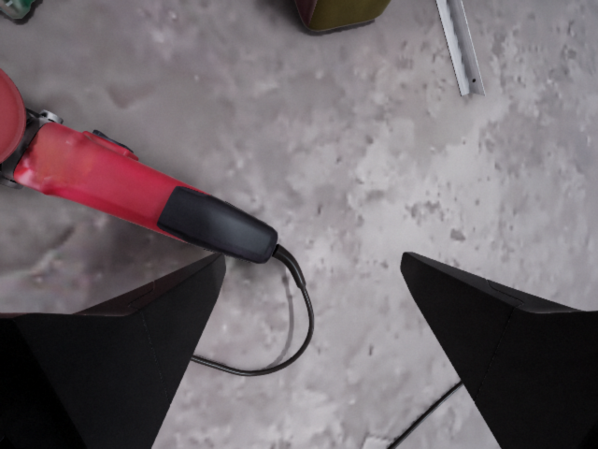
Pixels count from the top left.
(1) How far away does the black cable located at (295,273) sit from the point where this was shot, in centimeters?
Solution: 22.4 centimeters
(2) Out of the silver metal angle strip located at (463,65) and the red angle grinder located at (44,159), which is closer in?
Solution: The red angle grinder
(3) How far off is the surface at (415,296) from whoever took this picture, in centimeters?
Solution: 9.7 centimeters
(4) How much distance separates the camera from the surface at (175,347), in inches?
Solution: 2.8 inches
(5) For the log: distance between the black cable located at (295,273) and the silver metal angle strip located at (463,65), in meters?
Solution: 0.374 meters
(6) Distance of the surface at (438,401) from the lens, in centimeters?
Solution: 32.6 centimeters
